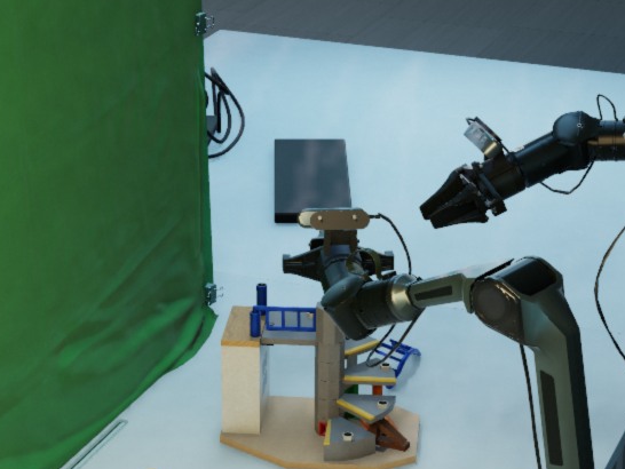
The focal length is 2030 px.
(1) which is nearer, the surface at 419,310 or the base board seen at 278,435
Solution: the surface at 419,310
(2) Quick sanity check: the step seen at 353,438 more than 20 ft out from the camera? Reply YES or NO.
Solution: NO
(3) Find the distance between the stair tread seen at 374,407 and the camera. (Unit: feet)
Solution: 9.1 ft
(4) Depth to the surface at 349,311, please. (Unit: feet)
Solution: 8.1 ft
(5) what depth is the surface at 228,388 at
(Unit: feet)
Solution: 9.2 ft
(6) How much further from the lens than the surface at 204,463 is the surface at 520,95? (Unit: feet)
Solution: 5.2 ft
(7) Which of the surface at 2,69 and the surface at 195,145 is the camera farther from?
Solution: the surface at 195,145
